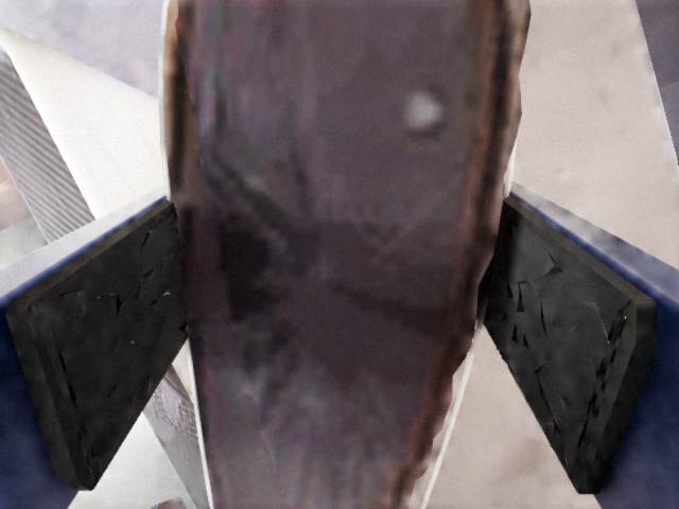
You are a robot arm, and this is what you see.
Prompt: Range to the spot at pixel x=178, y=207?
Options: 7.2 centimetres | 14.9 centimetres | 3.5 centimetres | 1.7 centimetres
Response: 7.2 centimetres

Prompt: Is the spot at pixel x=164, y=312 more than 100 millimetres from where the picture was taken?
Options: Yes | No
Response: No

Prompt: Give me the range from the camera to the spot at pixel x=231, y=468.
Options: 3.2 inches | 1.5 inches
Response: 3.2 inches

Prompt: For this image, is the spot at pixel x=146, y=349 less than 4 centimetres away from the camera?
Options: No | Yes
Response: No

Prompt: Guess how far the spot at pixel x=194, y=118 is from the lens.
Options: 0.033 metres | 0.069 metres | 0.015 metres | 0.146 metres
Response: 0.069 metres

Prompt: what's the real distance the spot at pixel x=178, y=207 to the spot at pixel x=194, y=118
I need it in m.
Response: 0.015 metres

